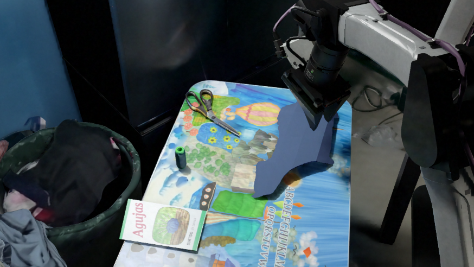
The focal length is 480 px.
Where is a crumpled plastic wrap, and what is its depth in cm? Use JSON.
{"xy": [372, 137], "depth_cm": 180.0}
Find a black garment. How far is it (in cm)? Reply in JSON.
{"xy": [68, 198], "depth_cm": 122.8}
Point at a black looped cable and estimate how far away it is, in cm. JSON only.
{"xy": [368, 86], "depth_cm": 203.6}
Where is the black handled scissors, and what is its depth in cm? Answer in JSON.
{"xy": [211, 114], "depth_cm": 110.3}
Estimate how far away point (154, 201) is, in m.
0.931
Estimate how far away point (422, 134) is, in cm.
54.5
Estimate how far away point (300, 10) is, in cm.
71.9
